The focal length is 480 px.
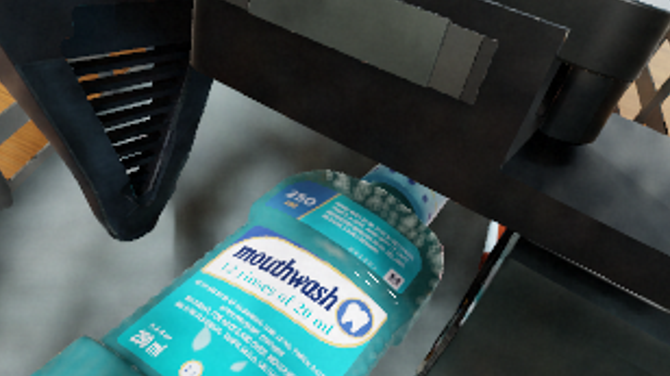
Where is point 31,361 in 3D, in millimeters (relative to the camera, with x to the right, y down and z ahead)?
(-98, 59, 164)

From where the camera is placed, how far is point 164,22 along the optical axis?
0.126 metres

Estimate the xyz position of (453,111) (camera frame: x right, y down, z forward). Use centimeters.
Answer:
(1.3, -0.7, 5.0)

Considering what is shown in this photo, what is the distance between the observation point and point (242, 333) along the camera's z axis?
0.135m

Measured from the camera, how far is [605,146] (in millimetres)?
63

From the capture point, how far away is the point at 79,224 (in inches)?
8.12

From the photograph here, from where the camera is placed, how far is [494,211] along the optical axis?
0.051 meters

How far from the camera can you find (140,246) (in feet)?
0.660

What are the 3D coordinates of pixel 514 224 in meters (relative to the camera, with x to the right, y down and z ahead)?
(0.020, 0.004, 0.050)

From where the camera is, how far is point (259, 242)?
16.2cm

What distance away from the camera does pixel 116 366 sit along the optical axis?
0.411 feet

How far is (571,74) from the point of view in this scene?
44 millimetres
